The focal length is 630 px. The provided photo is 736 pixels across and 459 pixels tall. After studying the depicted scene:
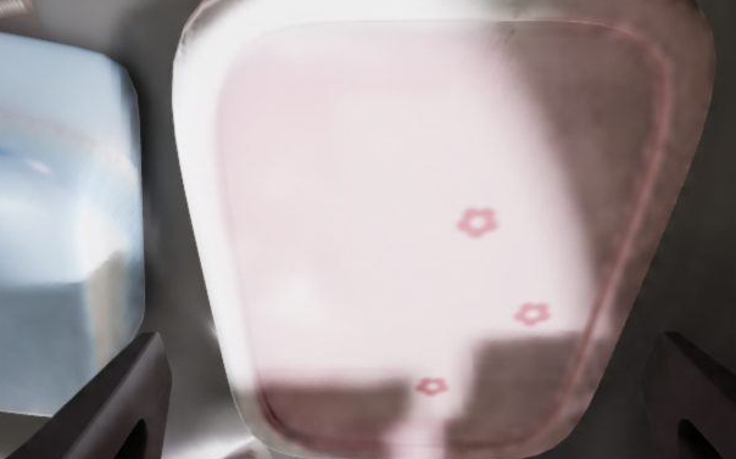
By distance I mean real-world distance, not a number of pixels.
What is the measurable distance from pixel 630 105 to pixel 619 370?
0.398 ft

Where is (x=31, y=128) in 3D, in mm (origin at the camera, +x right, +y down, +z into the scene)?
(-63, -19, 118)

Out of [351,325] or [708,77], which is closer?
[708,77]

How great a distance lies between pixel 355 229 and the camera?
98mm

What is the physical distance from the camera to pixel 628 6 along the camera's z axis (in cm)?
7.3

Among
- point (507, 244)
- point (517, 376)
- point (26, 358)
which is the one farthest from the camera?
point (26, 358)

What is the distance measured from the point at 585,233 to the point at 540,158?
1.7 centimetres

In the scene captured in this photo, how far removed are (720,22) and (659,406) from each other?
0.244ft

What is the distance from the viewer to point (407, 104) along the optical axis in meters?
0.08

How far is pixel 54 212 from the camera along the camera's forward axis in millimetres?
122

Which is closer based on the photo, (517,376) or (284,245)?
(284,245)

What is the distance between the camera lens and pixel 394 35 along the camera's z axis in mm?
77

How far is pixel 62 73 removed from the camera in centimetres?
13.0

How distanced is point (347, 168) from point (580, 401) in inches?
2.78

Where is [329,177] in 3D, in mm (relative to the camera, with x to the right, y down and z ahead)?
(-6, -8, 91)

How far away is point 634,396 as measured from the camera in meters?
0.18

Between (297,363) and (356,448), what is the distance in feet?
0.10

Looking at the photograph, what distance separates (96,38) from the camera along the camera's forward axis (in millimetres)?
138

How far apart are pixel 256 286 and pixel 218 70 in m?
0.04

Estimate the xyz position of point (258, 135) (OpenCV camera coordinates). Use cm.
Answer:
(-1.5, -1.3, 8.7)

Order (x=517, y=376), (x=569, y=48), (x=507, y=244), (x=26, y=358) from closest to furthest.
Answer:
(x=569, y=48) < (x=507, y=244) < (x=517, y=376) < (x=26, y=358)

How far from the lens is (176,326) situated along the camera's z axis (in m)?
0.20
